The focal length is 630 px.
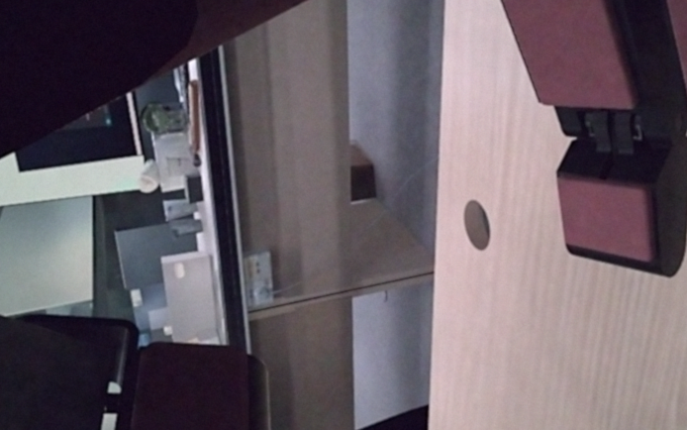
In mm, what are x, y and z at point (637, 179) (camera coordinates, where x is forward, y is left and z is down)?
(139, -67, -8)

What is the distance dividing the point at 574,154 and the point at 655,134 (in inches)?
0.86

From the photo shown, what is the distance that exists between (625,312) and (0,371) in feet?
1.346

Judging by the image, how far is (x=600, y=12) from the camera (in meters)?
0.116

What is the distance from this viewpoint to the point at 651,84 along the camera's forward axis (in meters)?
0.126

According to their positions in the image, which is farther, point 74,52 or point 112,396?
point 112,396

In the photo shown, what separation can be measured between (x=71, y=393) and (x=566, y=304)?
441 mm

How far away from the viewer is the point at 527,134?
50.6cm

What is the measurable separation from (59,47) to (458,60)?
58.5 centimetres

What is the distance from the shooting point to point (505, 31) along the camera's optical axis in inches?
20.00

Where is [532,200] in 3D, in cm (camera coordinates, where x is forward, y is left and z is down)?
(51.6, -15.8, -1.2)

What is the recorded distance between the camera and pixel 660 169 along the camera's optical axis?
0.137 meters

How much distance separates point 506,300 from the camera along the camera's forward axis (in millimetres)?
586

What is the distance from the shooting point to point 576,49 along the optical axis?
0.414ft

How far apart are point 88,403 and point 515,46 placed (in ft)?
1.489

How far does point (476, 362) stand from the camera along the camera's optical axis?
2.189ft

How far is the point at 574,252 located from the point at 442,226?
1.726 ft

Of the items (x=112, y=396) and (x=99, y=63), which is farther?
(x=112, y=396)

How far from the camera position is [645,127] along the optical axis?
137 millimetres

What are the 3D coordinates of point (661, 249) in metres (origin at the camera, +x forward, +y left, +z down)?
(0.142, -0.074, 0.008)
